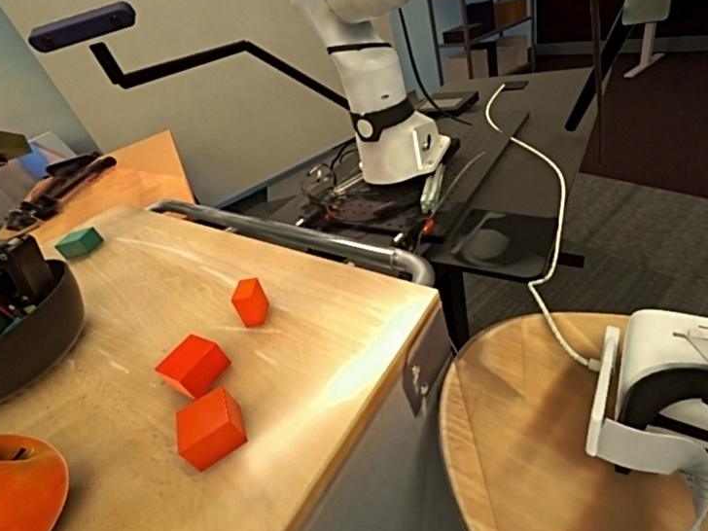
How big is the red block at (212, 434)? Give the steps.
Actual size ≈ 4.2 cm
Edge pixels: (191, 403), (226, 455)
Apparent size = √((226 − 191)² + (455 − 403)²) = 63 px
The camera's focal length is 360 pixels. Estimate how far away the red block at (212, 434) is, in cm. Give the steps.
Distance from the camera = focal length × actual size / apparent size = 360 × 4.2 / 63 = 24.0 cm
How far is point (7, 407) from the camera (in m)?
0.33
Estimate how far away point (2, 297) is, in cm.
33.1
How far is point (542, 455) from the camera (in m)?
0.29
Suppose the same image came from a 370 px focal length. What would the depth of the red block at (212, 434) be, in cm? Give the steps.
Distance from the camera = focal length × actual size / apparent size = 370 × 4.2 / 63 = 24.7 cm
